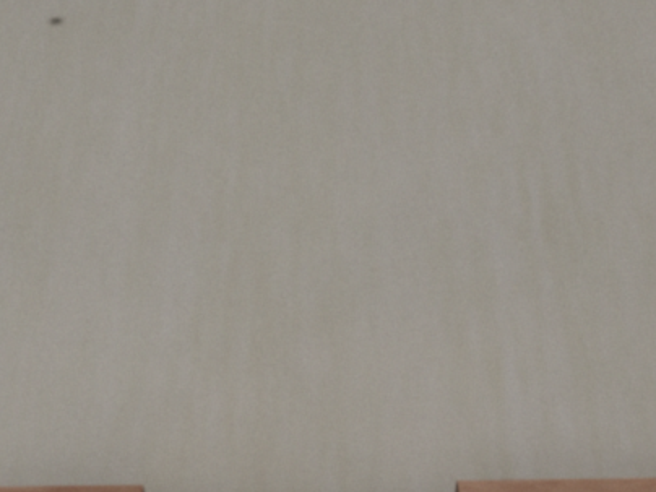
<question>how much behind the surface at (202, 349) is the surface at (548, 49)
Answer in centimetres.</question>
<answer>3.4</answer>
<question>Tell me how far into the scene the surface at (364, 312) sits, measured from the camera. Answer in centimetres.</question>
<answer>16.7</answer>
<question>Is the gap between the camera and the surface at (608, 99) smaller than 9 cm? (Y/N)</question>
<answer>N.</answer>
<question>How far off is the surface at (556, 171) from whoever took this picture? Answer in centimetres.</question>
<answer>18.2</answer>
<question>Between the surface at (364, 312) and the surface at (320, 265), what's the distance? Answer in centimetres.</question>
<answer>1.0</answer>
